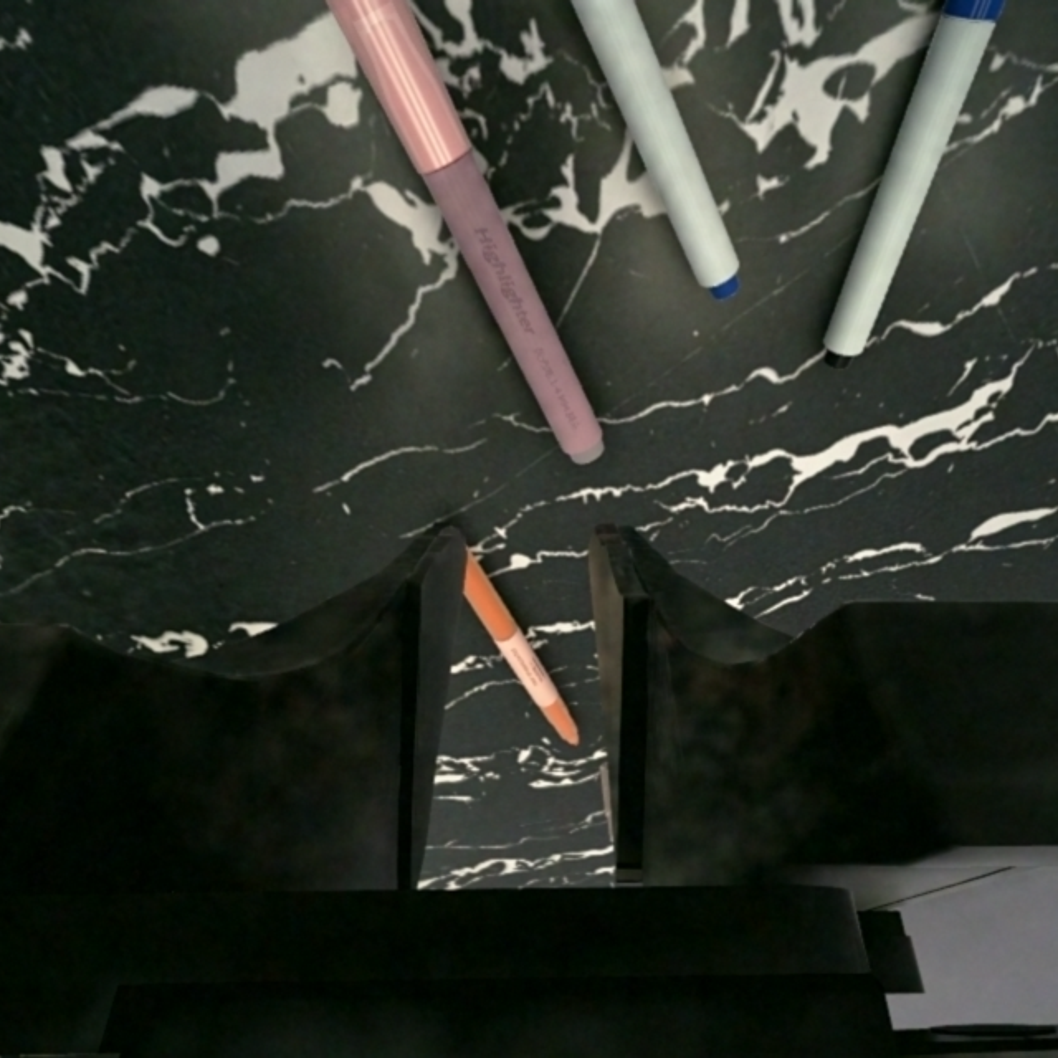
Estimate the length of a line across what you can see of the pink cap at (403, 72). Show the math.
True size ~ 1.2 cm
Edges: (373, 89), (432, 57)
Size in pixels = sqrt((432 - 373)**2 + (89 - 57)**2) = 67 px
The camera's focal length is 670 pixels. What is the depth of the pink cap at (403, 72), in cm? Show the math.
Distance = focal length * true size / size in pixels = 670 * 1.2 / 67 = 12.0 cm
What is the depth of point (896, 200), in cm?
14.1
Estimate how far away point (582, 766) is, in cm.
33.5
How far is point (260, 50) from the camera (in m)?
0.123
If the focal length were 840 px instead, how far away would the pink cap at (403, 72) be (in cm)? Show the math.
Distance = focal length * true size / size in pixels = 840 * 1.2 / 67 = 15.0 cm
